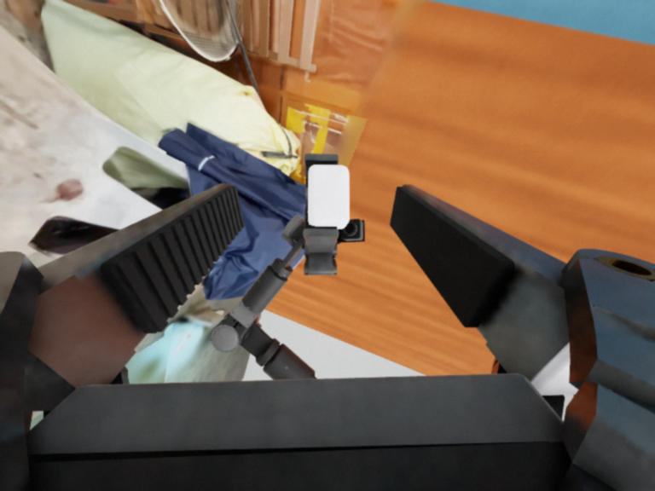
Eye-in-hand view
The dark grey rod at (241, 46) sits 67 centimeters from the camera.
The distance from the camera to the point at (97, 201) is 42 centimeters.
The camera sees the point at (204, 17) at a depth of 59 centimeters.
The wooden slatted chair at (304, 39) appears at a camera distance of 67 centimeters.
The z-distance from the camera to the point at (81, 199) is 40 centimeters.
